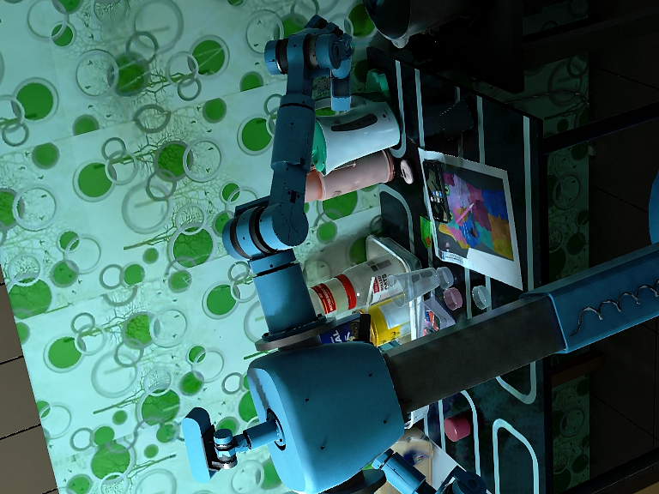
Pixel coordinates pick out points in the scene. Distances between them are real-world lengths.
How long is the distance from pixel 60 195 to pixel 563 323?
4.179ft

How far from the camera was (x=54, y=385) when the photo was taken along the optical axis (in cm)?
314.0

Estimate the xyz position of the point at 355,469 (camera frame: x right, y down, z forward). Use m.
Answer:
(0.053, 0.447, 2.372)

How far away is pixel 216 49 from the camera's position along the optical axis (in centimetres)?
301.0

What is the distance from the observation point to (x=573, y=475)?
4.265 metres

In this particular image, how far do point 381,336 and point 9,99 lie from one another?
3.972ft

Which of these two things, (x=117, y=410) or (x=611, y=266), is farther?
(x=117, y=410)

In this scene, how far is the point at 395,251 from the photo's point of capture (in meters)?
3.307

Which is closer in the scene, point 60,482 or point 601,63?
point 60,482

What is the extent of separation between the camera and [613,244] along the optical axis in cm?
376.6

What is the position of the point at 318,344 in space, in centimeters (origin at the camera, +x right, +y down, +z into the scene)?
(-2.2, 19.9, 241.5)

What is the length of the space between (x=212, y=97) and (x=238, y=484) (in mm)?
1208

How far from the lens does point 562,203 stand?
3.762 metres

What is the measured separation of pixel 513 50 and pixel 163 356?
1.266 m

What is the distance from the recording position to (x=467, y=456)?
3.409 metres

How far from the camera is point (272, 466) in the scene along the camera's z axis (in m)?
3.592
